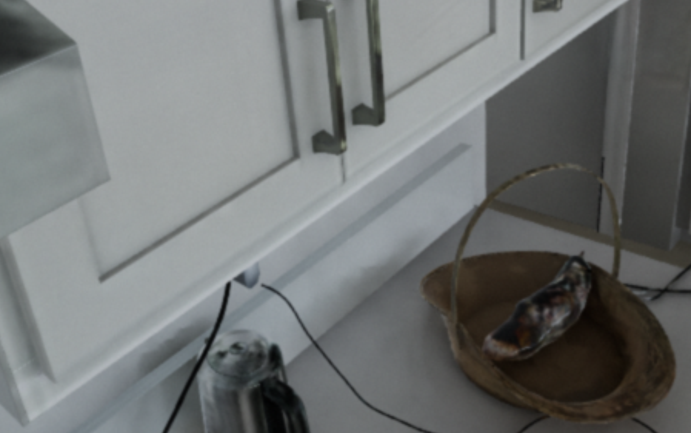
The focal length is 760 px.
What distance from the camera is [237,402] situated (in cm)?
104.6

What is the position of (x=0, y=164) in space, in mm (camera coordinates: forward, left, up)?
(256, 123, 18)

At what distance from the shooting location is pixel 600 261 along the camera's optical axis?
60.47 inches

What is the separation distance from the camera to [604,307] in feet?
4.442

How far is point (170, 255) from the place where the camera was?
0.622 m

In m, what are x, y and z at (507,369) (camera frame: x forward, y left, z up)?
(1.306, -0.241, -0.235)

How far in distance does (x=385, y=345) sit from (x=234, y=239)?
0.731 m

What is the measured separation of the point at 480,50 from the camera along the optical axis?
0.927 meters

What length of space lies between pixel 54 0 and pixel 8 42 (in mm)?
245

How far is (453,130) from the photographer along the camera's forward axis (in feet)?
5.277

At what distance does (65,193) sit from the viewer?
28.2 centimetres

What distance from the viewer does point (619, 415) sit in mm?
1149

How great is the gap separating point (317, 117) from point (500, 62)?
341 millimetres

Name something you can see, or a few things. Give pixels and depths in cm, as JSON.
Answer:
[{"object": "silver electric kettle", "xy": [254, 410], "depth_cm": 105.8}, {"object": "brown basket", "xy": [622, 356], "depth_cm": 131.6}]

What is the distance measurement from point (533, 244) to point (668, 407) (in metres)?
0.428
